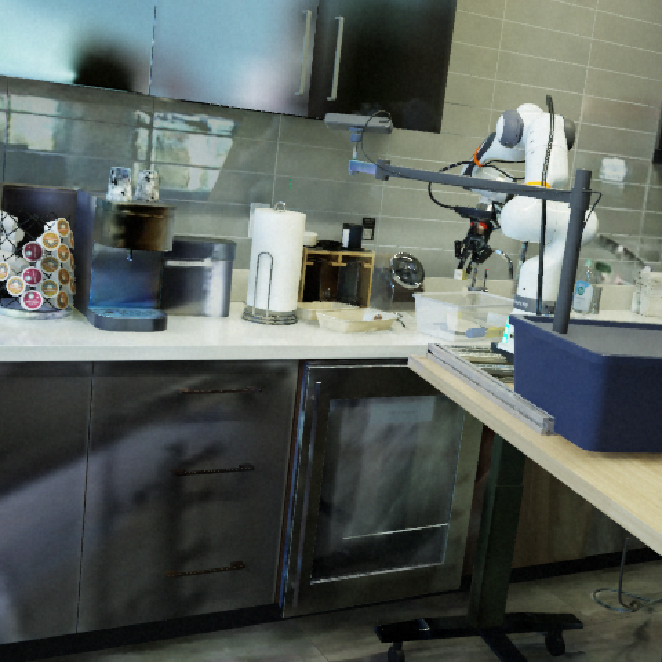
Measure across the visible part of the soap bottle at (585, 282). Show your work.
Real span ~ 20.7 cm
Endpoints: (581, 312), (590, 259)
Apparent span = sqrt((590 - 581)**2 + (312 - 259)**2) = 54 px
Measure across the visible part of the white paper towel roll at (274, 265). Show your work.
Real span ~ 28.8 cm
Endpoints: (271, 310), (280, 209)
Apparent span = sqrt((280 - 271)**2 + (310 - 209)**2) = 101 px
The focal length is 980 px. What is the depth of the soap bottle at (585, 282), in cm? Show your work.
Distance from the camera = focal length * real span / apparent span = 980 * 20.7 / 54 = 375.7 cm
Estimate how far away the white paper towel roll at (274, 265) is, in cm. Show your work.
Distance from the camera = focal length * real span / apparent span = 980 * 28.8 / 101 = 279.4 cm
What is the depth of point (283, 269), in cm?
280.0
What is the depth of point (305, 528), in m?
2.70
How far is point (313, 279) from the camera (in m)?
3.14
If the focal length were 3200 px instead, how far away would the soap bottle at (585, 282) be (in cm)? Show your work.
Distance from the camera = focal length * real span / apparent span = 3200 * 20.7 / 54 = 1226.7 cm
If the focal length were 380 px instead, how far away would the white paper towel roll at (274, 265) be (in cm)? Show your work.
Distance from the camera = focal length * real span / apparent span = 380 * 28.8 / 101 = 108.4 cm
